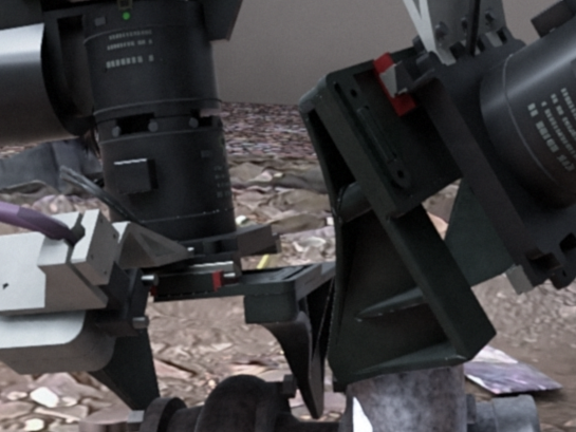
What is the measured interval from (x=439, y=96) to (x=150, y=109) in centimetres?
13.6

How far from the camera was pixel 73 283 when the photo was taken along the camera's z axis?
0.852 feet

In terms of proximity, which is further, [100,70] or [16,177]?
[16,177]

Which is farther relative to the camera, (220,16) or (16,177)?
(16,177)

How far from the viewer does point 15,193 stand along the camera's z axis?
54.60 inches

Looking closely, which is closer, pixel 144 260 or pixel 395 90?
pixel 395 90

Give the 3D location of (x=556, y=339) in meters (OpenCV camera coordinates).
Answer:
(0.250, 0.115, 0.737)

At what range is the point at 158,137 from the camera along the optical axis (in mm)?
345

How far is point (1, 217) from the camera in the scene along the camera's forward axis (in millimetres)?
250

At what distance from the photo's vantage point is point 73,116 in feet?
1.236

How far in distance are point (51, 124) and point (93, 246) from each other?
13.0 centimetres

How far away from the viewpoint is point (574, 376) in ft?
2.137

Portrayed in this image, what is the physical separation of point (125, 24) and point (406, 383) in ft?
0.619

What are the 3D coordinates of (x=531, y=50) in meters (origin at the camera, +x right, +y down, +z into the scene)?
(0.080, -0.055, 0.263)

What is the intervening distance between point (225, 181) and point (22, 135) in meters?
0.095

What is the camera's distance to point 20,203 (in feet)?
4.538

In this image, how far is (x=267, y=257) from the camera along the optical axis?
3.208 ft
